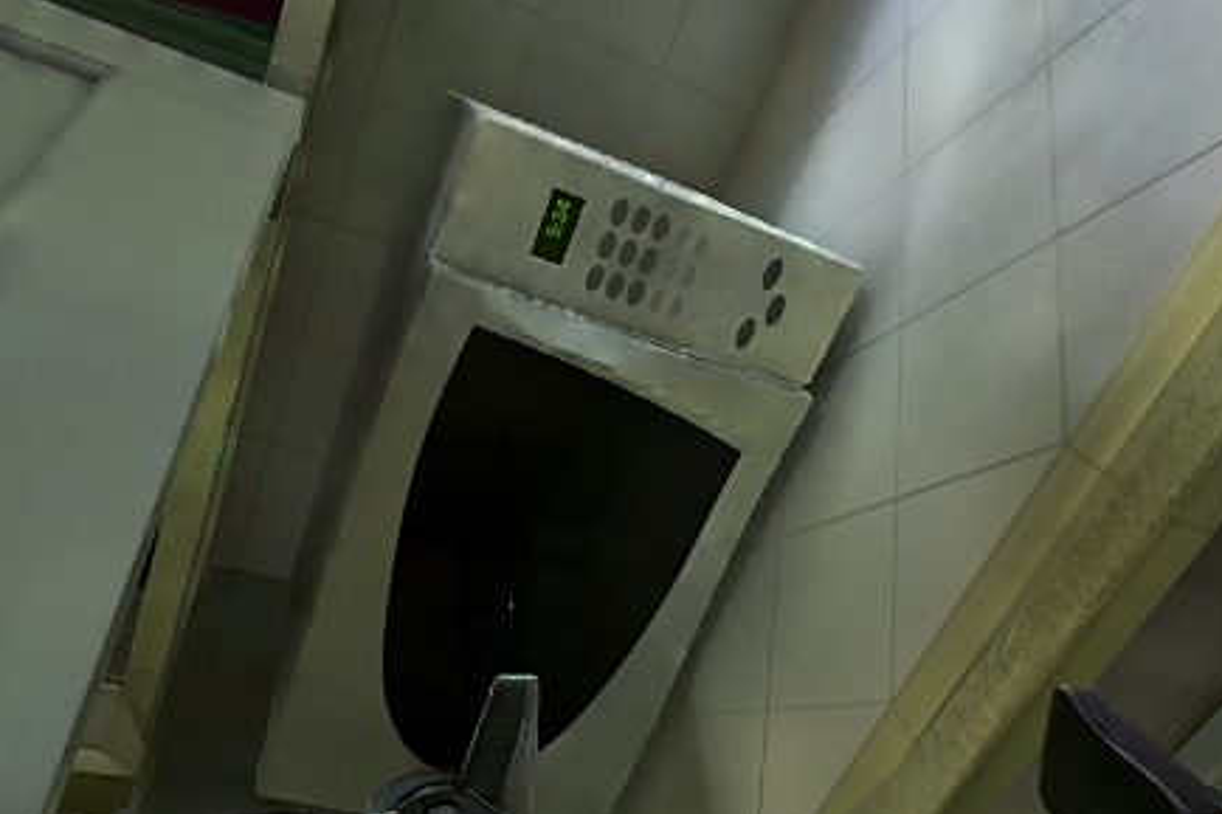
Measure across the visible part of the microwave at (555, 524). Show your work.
True size ~ 29.5 cm
Endpoints: (333, 433), (714, 590)
Size in pixels = sqrt((714 - 333)**2 + (590 - 433)**2) = 412 px
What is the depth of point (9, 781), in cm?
17.2
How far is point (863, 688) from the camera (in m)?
0.475
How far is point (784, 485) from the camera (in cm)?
59.5
